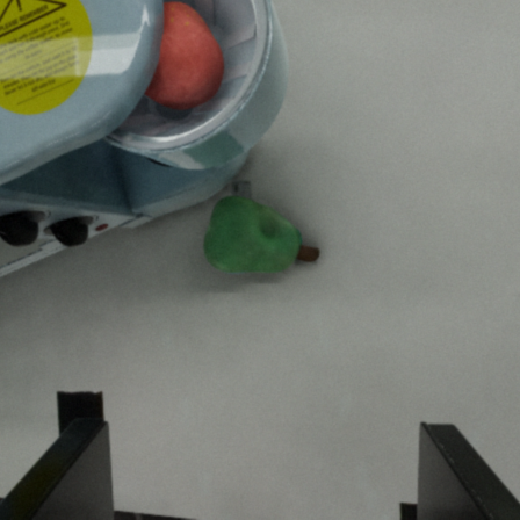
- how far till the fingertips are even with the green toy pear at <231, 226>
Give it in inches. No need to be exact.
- About 10 in, forward only.
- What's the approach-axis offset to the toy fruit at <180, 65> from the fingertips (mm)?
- Looks like 132 mm.
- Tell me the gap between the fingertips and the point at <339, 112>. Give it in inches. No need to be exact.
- The point at <339, 112> is 13 in away.
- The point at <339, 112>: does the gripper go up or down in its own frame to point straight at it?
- Go up.
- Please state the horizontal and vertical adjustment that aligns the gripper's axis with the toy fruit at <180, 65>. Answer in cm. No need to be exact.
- It's 4 cm left and 12 cm up.
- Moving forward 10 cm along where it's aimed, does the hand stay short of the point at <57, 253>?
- Yes.
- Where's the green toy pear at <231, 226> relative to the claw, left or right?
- Left.
